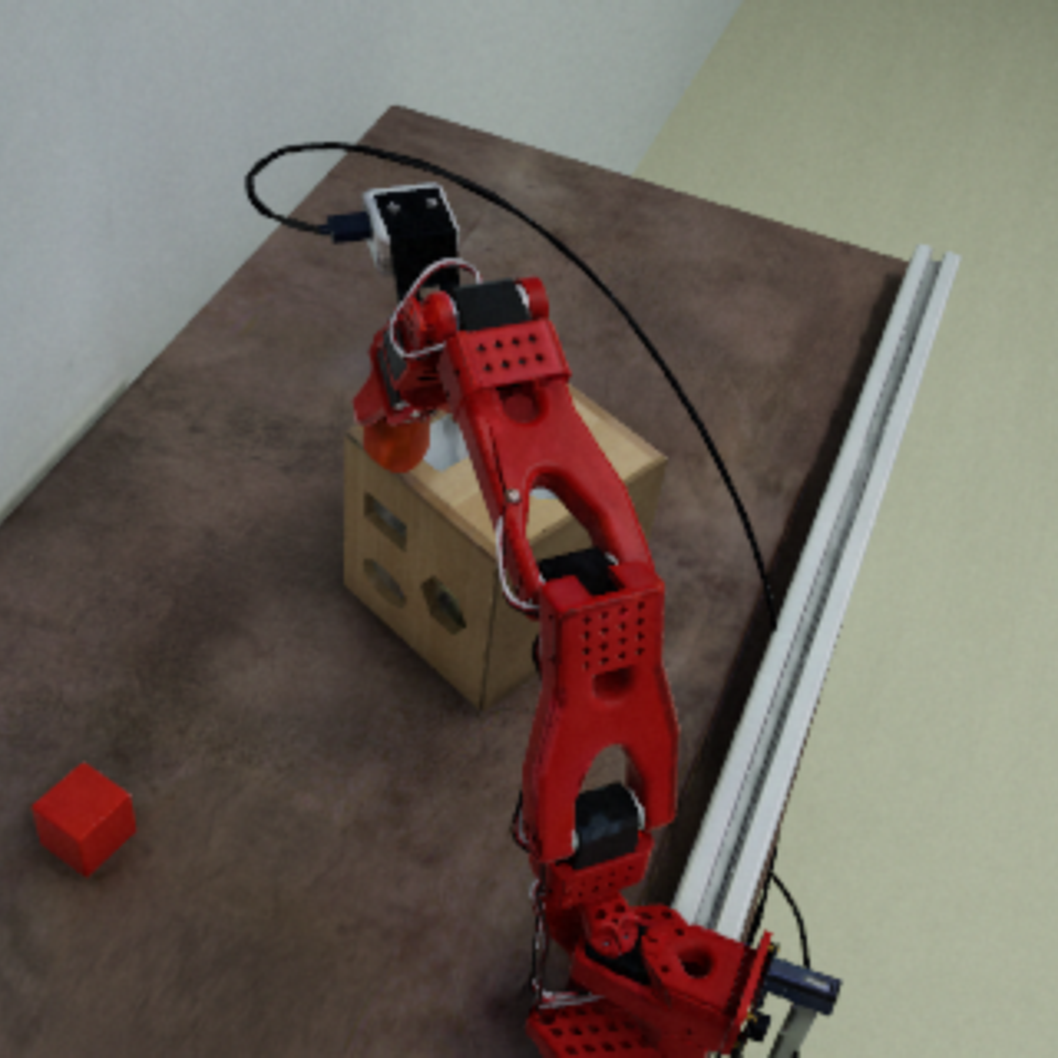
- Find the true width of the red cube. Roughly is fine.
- Roughly 0.05 metres.
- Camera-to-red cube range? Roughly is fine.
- I'd say 0.77 metres.
